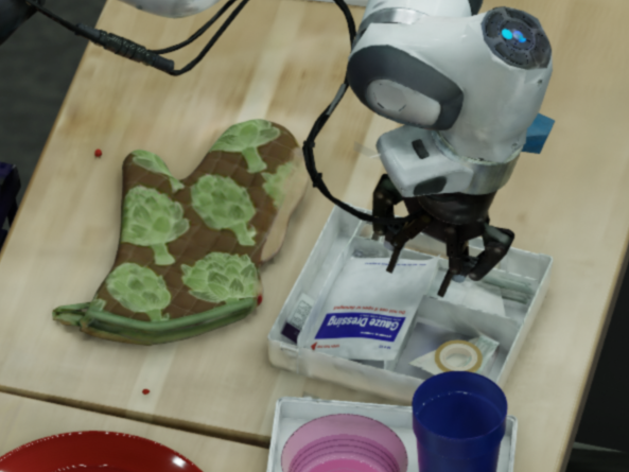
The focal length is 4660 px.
| real distance the spot at pixel column 570, row 261 to the blue cup at column 471, row 416 | 33 cm |
| measured depth of the blue cup at column 471, row 416 | 434 cm |
| depth to the spot at pixel column 570, row 261 | 462 cm |
| depth of the spot at pixel column 173, row 251 | 459 cm |
| distance camera to the spot at pixel column 212, row 99 | 478 cm |
